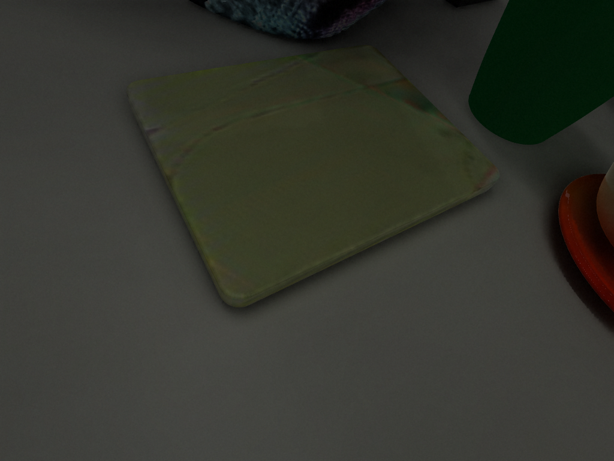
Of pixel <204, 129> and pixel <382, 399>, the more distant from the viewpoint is pixel <204, 129>.
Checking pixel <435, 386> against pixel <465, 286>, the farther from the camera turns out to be pixel <465, 286>.
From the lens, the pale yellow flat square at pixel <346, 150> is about six inches away.
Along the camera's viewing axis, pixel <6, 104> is five inches out.
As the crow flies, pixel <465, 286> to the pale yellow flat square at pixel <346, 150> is three inches.
